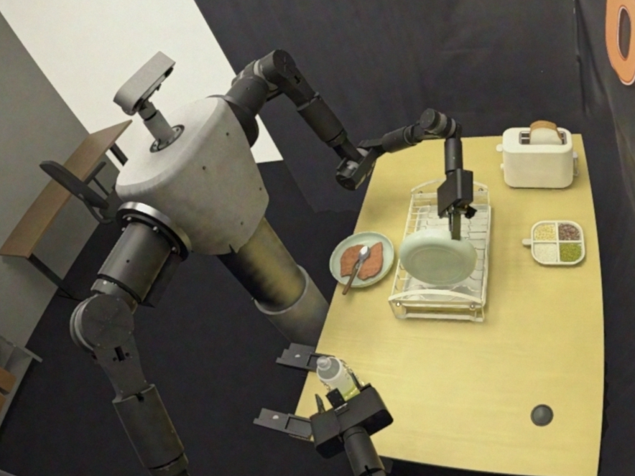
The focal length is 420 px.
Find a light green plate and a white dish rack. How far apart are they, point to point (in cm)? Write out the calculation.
Light green plate: pixel (416, 255), depth: about 101.9 cm
White dish rack: pixel (477, 302), depth: about 98.8 cm
Gap in the image plane: about 19.0 cm
Depth gap = 101.9 - 98.8 = 3.1 cm
Straight-line distance = sqrt(gap in the image plane^2 + depth gap^2) = sqrt(19.0^2 + 3.1^2) = 19.3 cm
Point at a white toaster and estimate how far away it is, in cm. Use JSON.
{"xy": [550, 162], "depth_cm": 112.9}
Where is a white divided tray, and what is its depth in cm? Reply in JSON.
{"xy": [564, 236], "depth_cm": 107.6}
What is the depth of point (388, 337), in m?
1.106
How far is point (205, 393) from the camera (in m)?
2.091
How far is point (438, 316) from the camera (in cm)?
107.6
